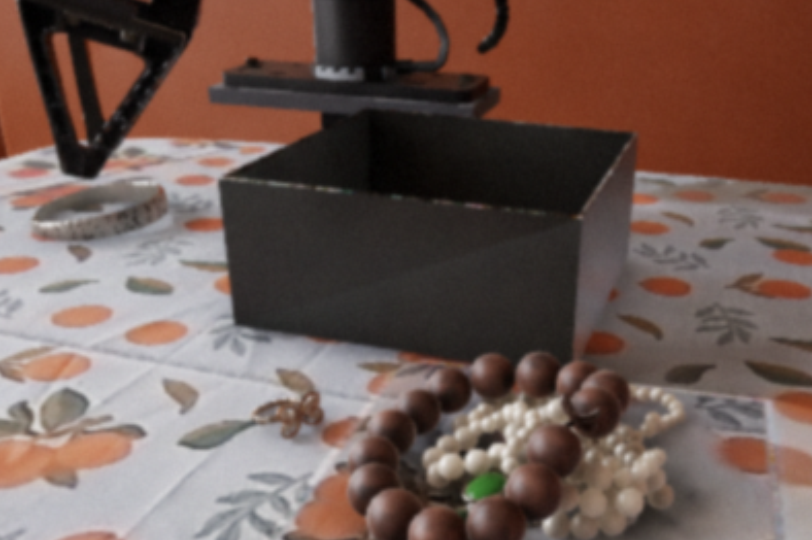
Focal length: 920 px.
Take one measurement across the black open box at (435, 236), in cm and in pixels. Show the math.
True size ≈ 16.7 cm
Opposite edges: (222, 217), (628, 255)
Size in pixels = √((628 − 222)² + (255 − 217)²) = 408 px
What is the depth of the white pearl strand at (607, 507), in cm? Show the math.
True size ≈ 1.7 cm
Opposite edges: (607, 468), (607, 535)
Size in pixels = 535 − 468 = 67 px
Distance = focal length × true size ÷ size in pixels = 920 × 1.7 ÷ 67 = 23.3 cm
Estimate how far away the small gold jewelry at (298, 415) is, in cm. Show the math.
True size ≈ 1.9 cm
Opposite edges: (261, 424), (322, 410)
Size in pixels = √((322 − 261)² + (424 − 410)²) = 63 px
Distance = focal length × true size ÷ size in pixels = 920 × 1.9 ÷ 63 = 27.7 cm
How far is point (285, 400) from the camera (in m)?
0.296
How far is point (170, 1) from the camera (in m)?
0.422
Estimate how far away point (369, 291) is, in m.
0.325
